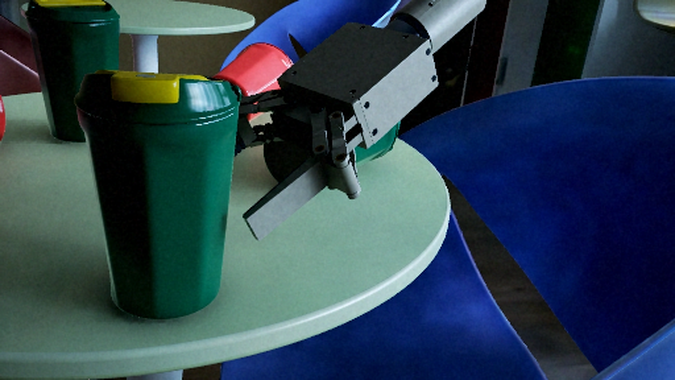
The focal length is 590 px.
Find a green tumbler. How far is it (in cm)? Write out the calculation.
Position in the image: (140, 213)
Edges: (99, 212), (227, 214)
Apparent span = √((227 - 99)² + (214 - 212)²) = 128 px
True span ≈ 7.1 cm
Distance = focal length × true span / apparent span = 590 × 7.1 / 128 = 32.7 cm
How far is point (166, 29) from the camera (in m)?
1.37
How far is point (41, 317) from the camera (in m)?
0.34
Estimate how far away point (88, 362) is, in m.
0.32
